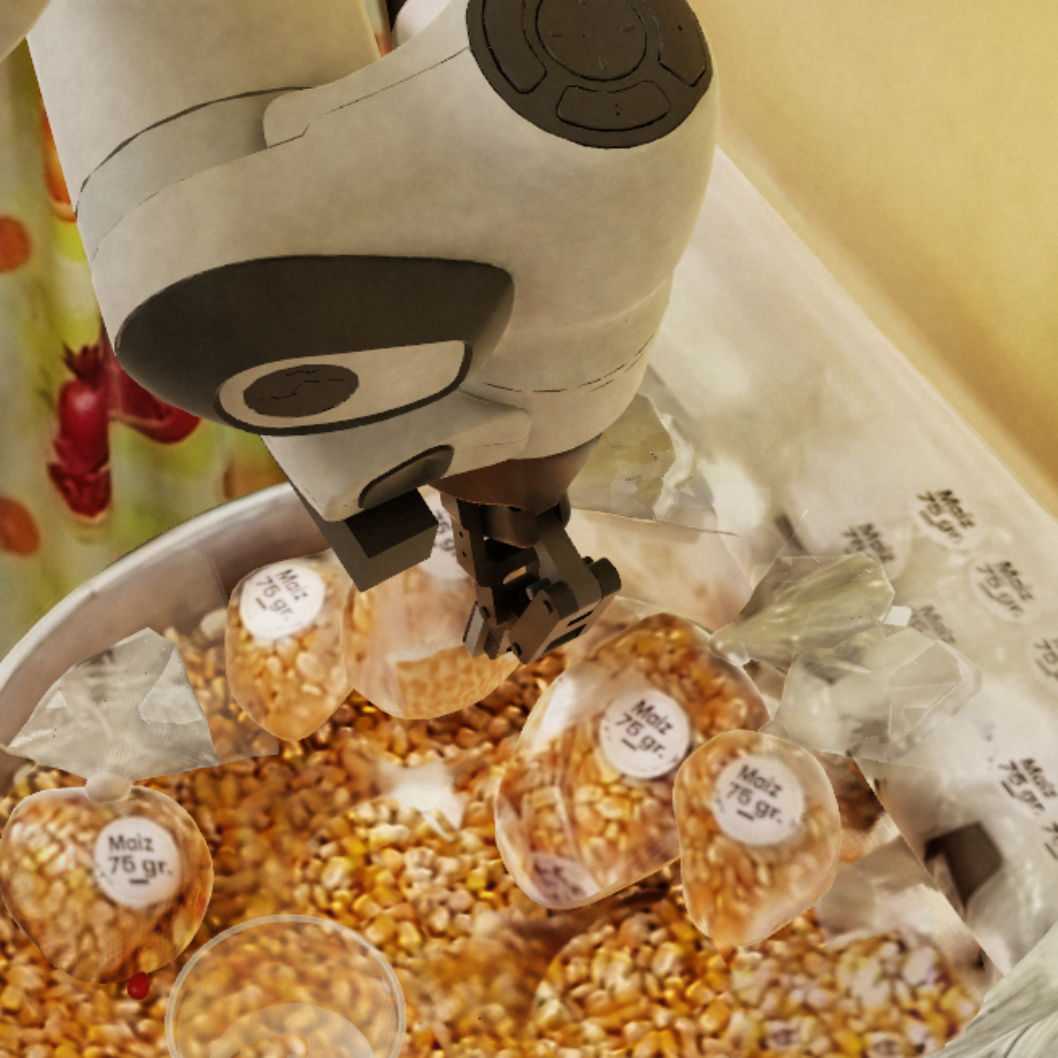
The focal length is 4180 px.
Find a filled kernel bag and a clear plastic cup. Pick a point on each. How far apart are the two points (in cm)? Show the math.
Filled kernel bag: at (124, 862), depth ≈ 138.7 cm
Clear plastic cup: at (349, 1039), depth ≈ 139.6 cm
Gap in the image plane ≈ 9.5 cm
Depth gap = 139.6 − 138.7 = 0.9 cm
Total distance = √(gap in the image plane² + depth gap²) = √(9.5² + 0.9²) = 9.5 cm
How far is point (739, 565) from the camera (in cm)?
146.1
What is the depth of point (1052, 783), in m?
1.391
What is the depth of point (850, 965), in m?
1.447
